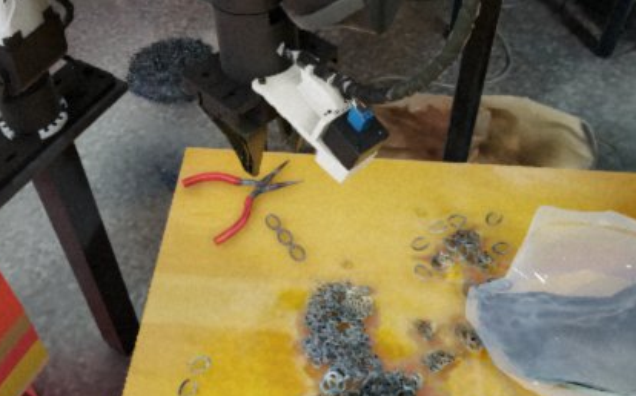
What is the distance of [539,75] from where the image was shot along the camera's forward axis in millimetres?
1571

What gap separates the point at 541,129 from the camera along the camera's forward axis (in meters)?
1.276

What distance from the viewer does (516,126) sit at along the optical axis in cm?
127.7

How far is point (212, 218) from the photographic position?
27.29 inches

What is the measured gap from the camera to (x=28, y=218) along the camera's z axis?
1.301 meters

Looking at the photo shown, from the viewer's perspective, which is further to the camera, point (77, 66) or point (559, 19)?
point (559, 19)

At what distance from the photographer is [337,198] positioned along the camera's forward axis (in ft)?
2.338

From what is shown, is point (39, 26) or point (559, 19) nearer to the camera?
point (39, 26)

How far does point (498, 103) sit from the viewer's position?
1336 millimetres

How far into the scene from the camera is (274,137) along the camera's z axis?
1443 mm

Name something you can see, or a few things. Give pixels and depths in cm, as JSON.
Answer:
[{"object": "red handled pliers", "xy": [265, 186], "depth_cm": 71.0}]

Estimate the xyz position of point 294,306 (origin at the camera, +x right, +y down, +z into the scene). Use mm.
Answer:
(-22, 98, 634)

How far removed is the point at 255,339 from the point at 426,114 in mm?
872

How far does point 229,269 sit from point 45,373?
0.619m

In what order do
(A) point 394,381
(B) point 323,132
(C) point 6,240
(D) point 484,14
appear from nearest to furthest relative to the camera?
(B) point 323,132 → (A) point 394,381 → (D) point 484,14 → (C) point 6,240

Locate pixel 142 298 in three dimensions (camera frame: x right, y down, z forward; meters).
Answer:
(-0.308, 0.176, 1.200)

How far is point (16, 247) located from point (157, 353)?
0.783m

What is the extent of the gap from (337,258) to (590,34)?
1.260m
